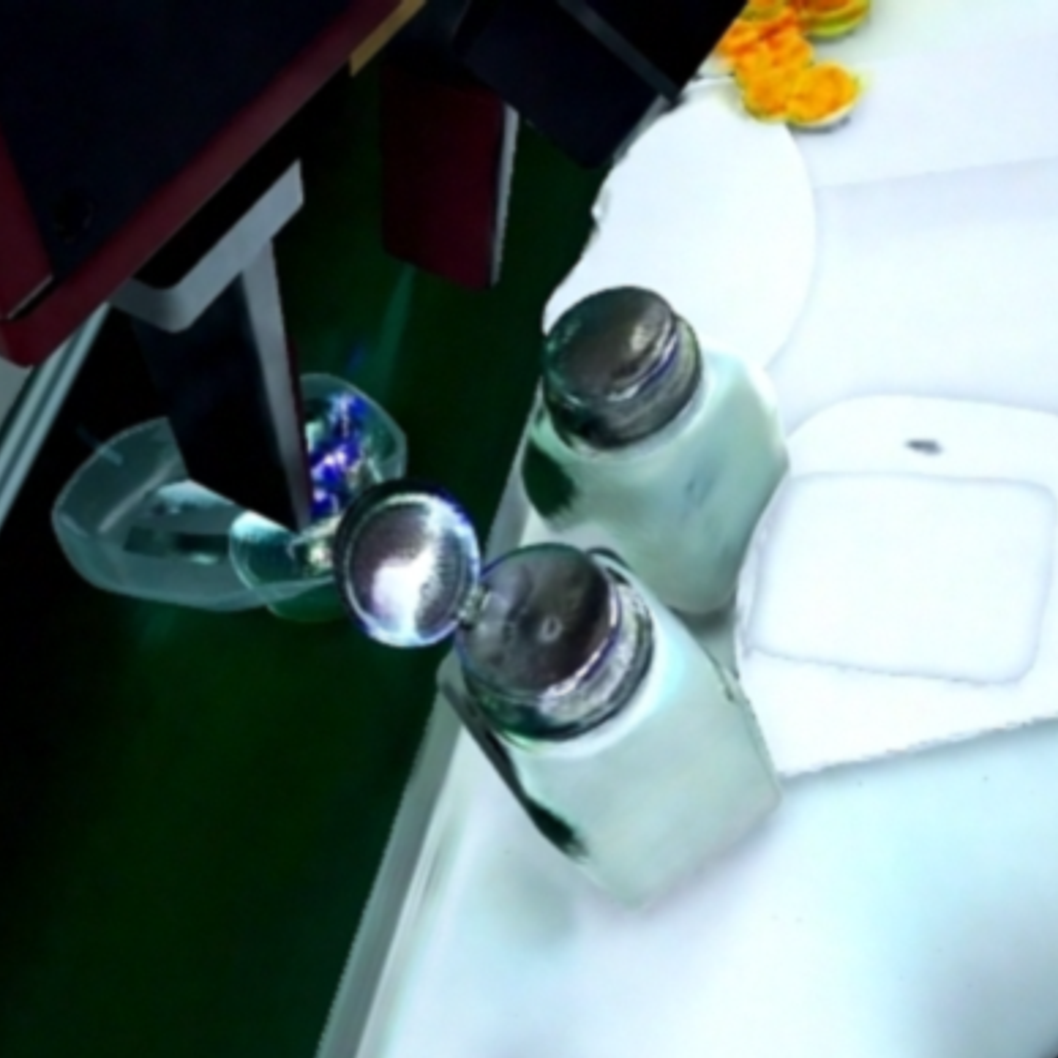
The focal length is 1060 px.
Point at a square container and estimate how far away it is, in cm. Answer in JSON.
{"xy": [609, 707], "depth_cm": 22.6}
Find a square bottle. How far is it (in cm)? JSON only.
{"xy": [672, 500], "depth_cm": 29.8}
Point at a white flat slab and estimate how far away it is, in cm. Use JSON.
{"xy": [939, 571], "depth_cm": 31.1}
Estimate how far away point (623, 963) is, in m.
0.313
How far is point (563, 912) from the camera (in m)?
0.327
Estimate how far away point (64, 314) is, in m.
0.095
